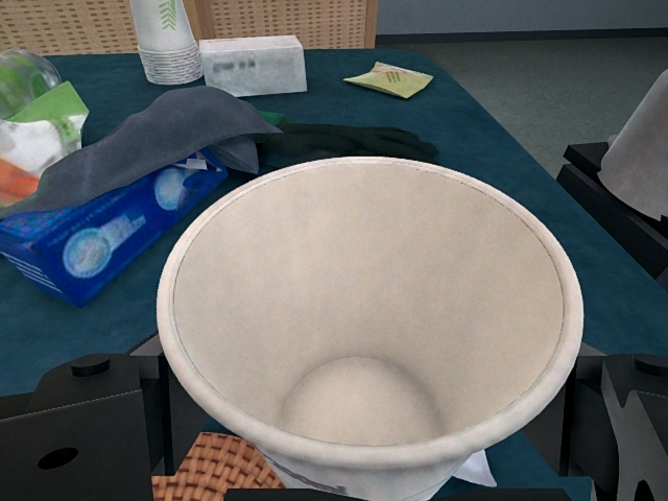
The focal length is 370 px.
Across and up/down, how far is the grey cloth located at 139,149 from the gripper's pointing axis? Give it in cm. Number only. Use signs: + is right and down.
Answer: (-13.7, -7.3)
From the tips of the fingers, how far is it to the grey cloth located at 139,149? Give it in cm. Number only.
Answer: 22.4
